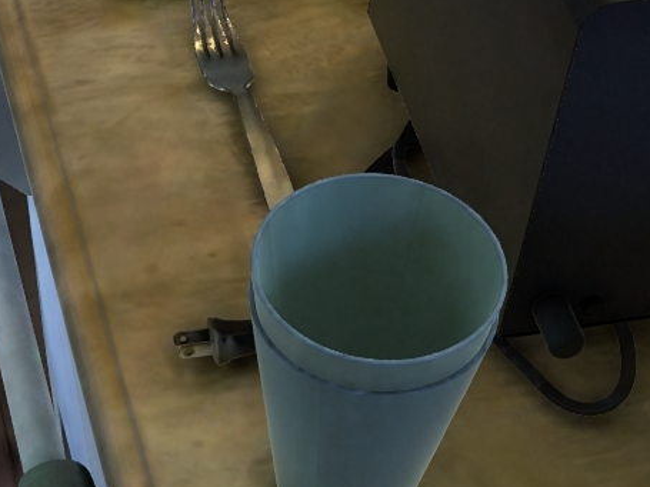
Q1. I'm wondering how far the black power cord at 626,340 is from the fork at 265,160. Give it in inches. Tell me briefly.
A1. Roughly 8.0 in in a straight line.

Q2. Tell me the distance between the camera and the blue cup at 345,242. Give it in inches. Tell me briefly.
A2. Maybe 21.7 in.

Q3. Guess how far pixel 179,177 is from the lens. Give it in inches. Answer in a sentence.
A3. Its depth is about 28.7 in.

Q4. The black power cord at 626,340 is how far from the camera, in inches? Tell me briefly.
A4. 24.8 in or so.

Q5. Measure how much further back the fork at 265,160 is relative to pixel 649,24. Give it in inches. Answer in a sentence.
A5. Depth difference is 7.9 in.

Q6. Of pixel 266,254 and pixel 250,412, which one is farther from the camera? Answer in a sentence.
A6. That's pixel 250,412.

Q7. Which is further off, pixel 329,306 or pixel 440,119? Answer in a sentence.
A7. Pixel 440,119 lies farther out.

